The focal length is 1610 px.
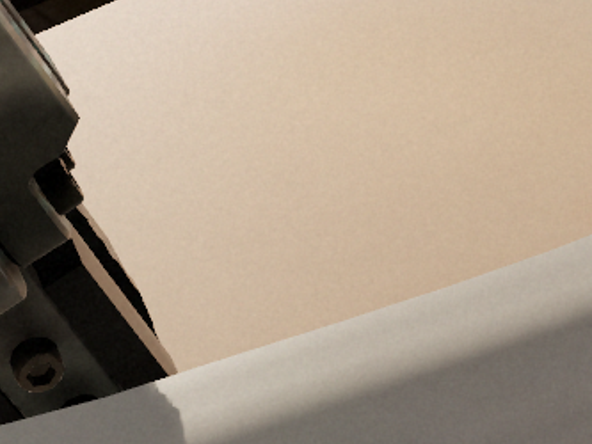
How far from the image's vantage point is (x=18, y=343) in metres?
0.167

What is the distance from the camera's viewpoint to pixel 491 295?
145mm

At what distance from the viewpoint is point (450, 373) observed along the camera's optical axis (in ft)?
0.451

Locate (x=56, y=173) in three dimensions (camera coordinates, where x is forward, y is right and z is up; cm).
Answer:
(15.0, -2.2, 0.5)

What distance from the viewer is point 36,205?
0.485 ft

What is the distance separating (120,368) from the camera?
6.81 inches

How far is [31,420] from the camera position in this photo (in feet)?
0.452

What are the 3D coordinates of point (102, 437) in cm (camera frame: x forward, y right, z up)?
(13.5, -1.6, -1.8)

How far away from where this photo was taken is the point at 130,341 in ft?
0.563

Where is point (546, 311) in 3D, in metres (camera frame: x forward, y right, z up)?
(0.142, 0.022, -0.008)

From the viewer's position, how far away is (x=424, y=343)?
140mm

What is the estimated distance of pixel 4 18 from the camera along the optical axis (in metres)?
0.129
